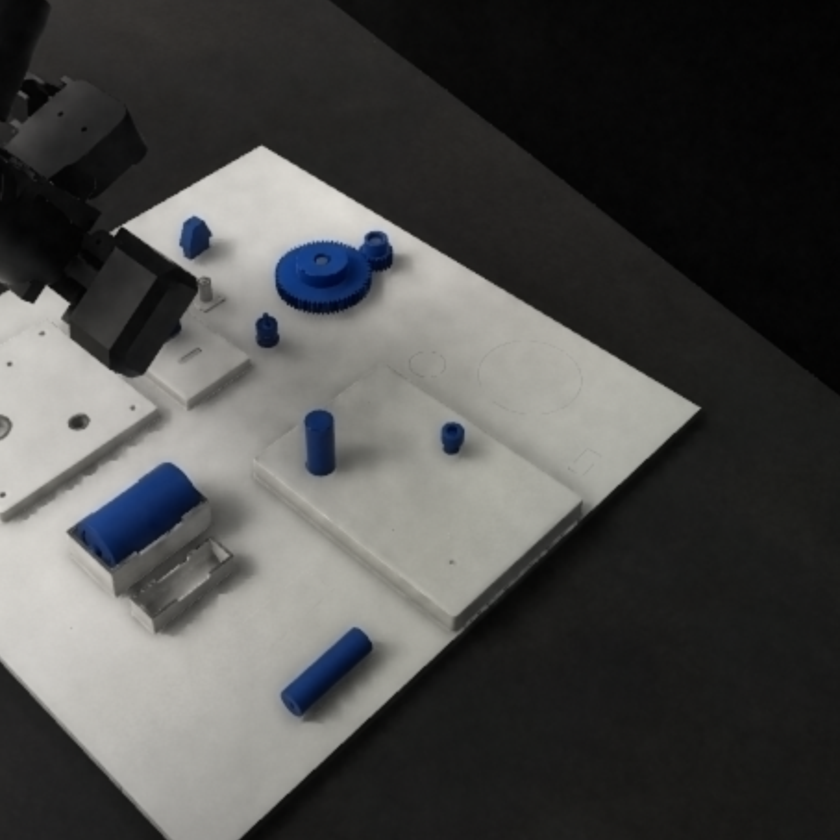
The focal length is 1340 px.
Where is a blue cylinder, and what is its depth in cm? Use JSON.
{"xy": [322, 461], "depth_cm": 72.6}
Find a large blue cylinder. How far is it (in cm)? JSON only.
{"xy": [163, 491], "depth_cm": 70.2}
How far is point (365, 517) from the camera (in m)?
0.711
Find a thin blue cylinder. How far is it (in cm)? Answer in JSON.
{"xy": [304, 696], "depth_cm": 63.2}
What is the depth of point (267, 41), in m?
1.113
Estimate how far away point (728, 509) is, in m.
0.738
